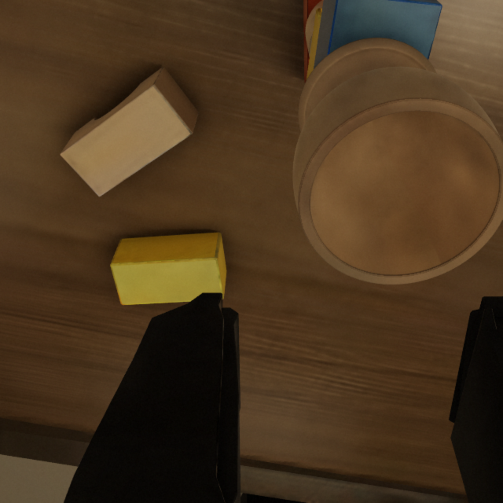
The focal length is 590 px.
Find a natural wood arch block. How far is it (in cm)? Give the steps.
Position in the image: (166, 111)
Endpoints: (78, 174), (185, 94)
Span in the image = sqrt((185 - 78)^2 + (174 - 94)^2) = 134 px
Actual span ≈ 6.7 cm
Depth = focal length * actual span / span in the image = 590 * 6.7 / 134 = 29.5 cm
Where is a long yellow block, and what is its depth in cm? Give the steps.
Position in the image: (164, 268)
Endpoints: (112, 272), (225, 265)
Span in the image = sqrt((225 - 112)^2 + (272 - 265)^2) = 113 px
Actual span ≈ 6.4 cm
Depth = focal length * actual span / span in the image = 590 * 6.4 / 113 = 33.4 cm
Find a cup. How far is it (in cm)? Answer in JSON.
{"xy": [378, 126], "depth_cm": 15.9}
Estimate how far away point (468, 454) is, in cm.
8.7
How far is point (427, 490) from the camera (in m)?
0.481
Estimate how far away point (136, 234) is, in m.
0.351
